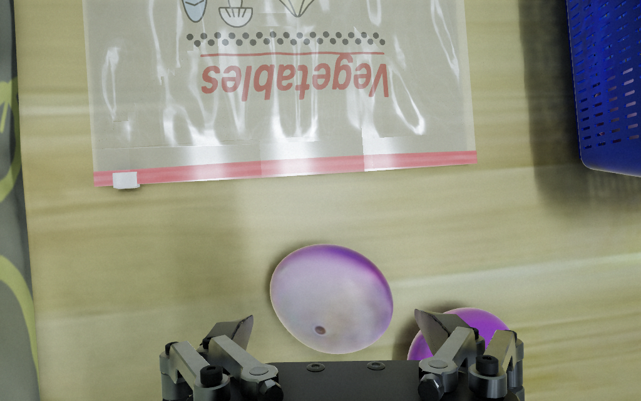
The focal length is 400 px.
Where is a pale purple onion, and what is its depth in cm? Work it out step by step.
Position in the image: (303, 293)
Endpoints: (288, 254), (375, 341)
Size in pixels = sqrt((375 - 288)^2 + (341 - 254)^2) = 123 px
True size ≈ 7.8 cm
Depth = focal length * true size / size in pixels = 400 * 7.8 / 123 = 25.4 cm
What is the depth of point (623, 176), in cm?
34.5
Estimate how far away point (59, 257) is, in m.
0.27
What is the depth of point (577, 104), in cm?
32.3
